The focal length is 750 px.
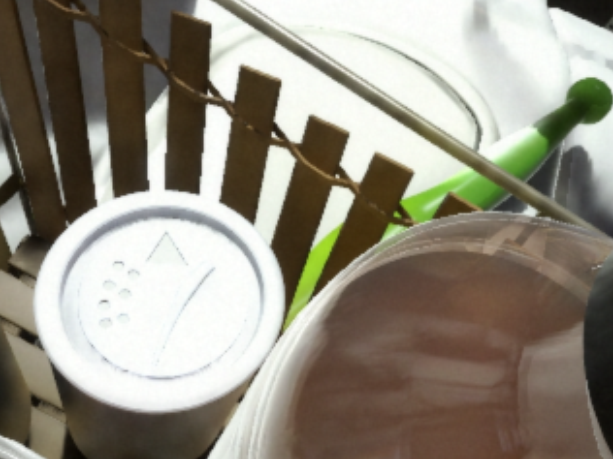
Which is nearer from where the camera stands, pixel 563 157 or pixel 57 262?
pixel 57 262

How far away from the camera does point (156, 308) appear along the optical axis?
5.41 inches

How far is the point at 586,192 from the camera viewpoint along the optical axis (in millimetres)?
314

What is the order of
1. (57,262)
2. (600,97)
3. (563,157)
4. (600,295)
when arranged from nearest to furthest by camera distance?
1. (600,295)
2. (57,262)
3. (600,97)
4. (563,157)

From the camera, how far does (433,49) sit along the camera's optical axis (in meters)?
0.319

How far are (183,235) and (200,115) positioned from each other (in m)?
0.050

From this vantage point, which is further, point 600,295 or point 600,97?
point 600,97

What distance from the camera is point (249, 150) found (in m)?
0.184

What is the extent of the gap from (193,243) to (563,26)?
0.361m

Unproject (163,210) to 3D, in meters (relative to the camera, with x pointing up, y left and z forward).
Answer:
(0.004, 0.026, 0.145)

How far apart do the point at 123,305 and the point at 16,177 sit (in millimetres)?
99

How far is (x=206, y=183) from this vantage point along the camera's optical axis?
0.259m

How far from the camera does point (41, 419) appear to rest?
21.0cm

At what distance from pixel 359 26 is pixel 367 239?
15.8 centimetres

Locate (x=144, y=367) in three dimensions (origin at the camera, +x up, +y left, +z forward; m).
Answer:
(-0.023, 0.027, 0.133)

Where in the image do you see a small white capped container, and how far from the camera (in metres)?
(130, 320), 0.136 metres

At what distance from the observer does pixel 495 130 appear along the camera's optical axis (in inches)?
12.04

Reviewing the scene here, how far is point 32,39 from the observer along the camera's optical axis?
28.2cm
